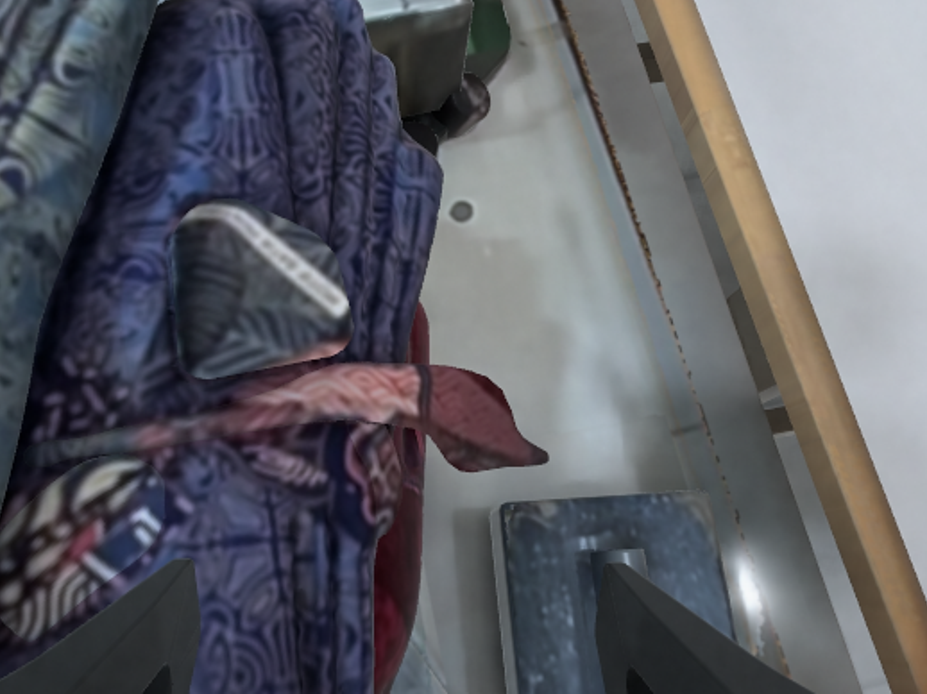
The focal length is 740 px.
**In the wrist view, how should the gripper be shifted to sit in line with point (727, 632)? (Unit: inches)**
right by 5.7 in, then down by 6.6 in

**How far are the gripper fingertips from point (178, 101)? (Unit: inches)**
about 6.3 in

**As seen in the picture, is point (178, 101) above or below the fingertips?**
above

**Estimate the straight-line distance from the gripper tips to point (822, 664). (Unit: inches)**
about 13.7 in

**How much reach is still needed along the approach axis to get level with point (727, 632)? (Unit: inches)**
about 6.3 in

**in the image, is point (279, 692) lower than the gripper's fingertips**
yes

